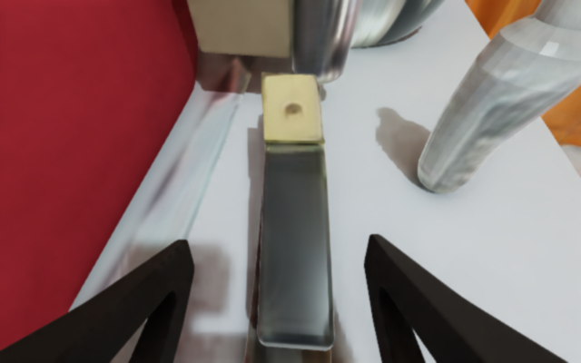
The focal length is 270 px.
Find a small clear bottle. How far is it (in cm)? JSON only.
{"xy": [509, 73], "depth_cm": 9.8}
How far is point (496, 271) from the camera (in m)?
0.129
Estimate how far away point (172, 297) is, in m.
0.076
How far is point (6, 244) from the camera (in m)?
0.099
